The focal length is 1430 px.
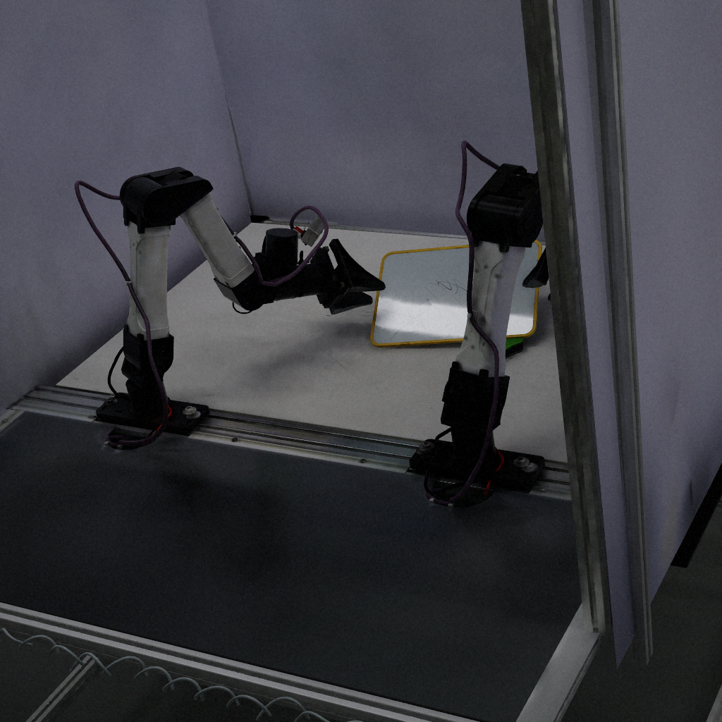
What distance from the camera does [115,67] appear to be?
8.987 feet

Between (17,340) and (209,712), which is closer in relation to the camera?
(17,340)

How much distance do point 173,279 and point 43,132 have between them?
495mm

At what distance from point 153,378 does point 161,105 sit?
72.9cm

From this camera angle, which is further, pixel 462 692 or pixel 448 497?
pixel 448 497

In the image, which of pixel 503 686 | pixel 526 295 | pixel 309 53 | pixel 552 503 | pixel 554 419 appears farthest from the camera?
pixel 309 53

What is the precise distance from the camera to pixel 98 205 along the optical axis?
8.989 ft

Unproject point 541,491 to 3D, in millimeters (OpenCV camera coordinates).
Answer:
(265, 190, 2097)

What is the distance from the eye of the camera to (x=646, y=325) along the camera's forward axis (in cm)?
180.4

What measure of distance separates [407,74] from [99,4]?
608 millimetres

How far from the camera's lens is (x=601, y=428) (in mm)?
1694

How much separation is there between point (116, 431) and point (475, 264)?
0.74 metres

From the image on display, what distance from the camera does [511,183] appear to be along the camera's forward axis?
2.10 metres

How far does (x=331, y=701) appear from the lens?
1.78 meters

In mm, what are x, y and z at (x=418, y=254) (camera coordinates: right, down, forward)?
(106, -197, 2644)

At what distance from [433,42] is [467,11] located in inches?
3.93

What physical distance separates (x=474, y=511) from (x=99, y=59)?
1196mm

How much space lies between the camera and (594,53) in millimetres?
1513

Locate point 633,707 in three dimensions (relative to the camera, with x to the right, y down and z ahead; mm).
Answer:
(528, 671, 2774)

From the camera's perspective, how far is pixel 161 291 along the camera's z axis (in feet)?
7.76

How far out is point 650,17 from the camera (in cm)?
169.3

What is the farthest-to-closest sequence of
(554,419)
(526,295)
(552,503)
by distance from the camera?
(526,295), (554,419), (552,503)

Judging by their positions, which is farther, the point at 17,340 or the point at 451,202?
the point at 451,202
